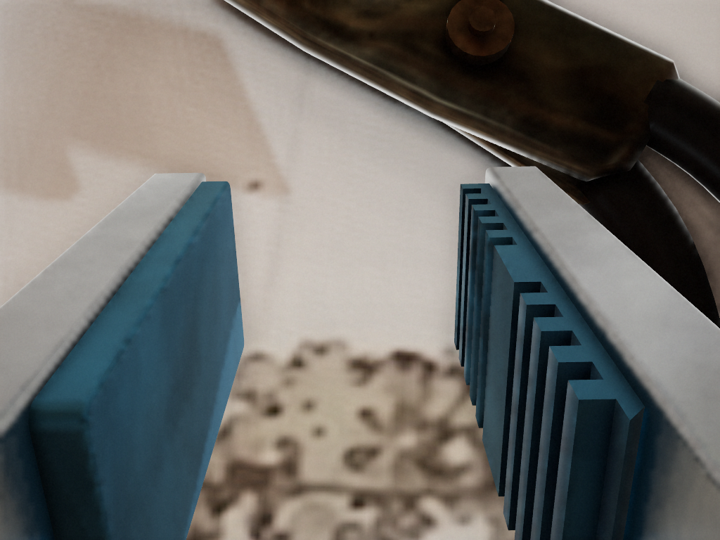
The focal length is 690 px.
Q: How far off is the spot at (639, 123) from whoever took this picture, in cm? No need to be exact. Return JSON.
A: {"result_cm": 11}
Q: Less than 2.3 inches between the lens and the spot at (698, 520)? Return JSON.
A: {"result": true}
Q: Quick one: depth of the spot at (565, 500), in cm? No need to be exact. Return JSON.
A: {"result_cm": 4}
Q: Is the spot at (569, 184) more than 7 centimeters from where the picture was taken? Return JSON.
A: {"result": true}
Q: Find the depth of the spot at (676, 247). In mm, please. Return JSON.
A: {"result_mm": 112}
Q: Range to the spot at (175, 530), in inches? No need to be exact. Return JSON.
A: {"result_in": 2}
